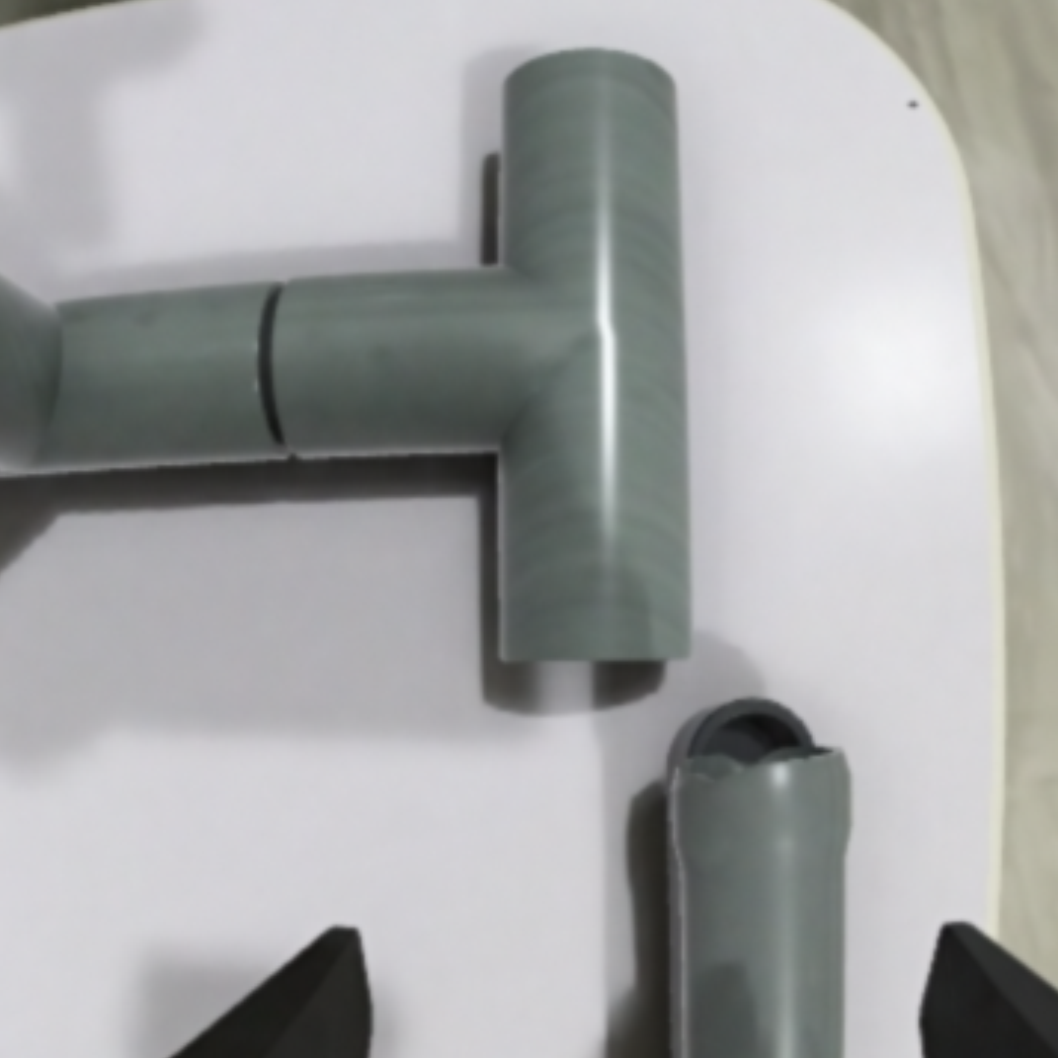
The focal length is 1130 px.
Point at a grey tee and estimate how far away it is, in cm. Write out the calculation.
Pixel: (611, 294)
Edges: (261, 362), (687, 352)
Apparent size = √((687 − 261)² + (362 − 352)²) = 426 px
Real size ≈ 6.8 cm
Distance = focal length × real size / apparent size = 1130 × 6.8 / 426 = 18.0 cm
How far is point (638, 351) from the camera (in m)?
0.171
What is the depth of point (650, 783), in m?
0.200
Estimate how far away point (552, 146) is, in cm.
17.1
